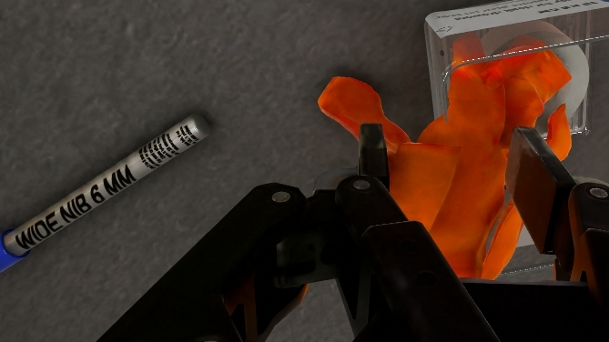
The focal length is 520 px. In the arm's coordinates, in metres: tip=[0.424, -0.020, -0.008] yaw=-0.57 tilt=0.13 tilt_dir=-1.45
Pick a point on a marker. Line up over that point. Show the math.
Marker: pixel (49, 223)
Going straight down, the gripper lands at: (441, 141)
Gap right in the image ≈ -0.173 m
Gap up in the image ≈ -0.088 m
Image right, in the arm's axes = (cos(yaw), sin(yaw)) = (cos(-0.57), sin(-0.57)) = (0.842, -0.540)
Image up, in the arm's axes = (-sin(yaw), cos(yaw)) = (0.540, 0.842)
Move = gap right × image right + gap up × image up = -0.173 × (0.842, -0.540) + (-0.088) × (0.540, 0.842) = (-0.193, 0.019) m
Target = tip + move = (0.424, -0.020) + (-0.193, 0.019) = (0.231, -0.001) m
Distance to move = √((-0.193)² + 0.019²) = 0.194 m
Lined up to begin with (within 0.02 m)? 0.194 ≥ 0.02, so no
